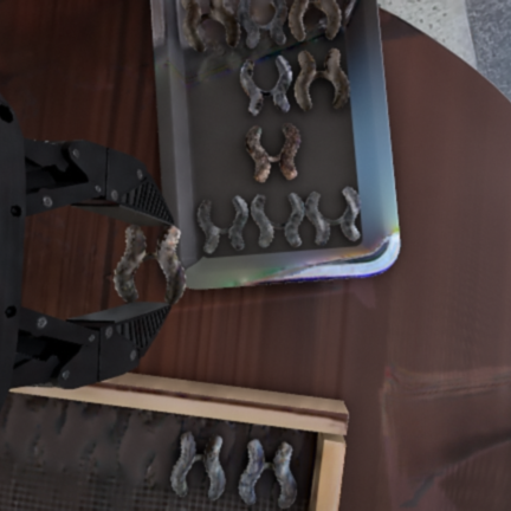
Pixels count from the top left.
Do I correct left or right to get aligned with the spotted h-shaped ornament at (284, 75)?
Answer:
Right.
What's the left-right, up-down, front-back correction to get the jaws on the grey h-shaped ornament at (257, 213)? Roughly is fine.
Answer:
0.07 metres to the right, 0.05 metres up, 0.05 metres forward.
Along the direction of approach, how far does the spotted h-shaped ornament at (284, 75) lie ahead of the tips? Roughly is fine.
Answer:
Roughly 0.05 metres.
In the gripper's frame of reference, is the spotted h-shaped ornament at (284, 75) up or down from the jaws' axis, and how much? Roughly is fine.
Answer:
0.17 metres up.
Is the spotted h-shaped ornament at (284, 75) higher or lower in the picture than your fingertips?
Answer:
Higher.
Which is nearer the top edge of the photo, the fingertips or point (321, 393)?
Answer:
The fingertips.
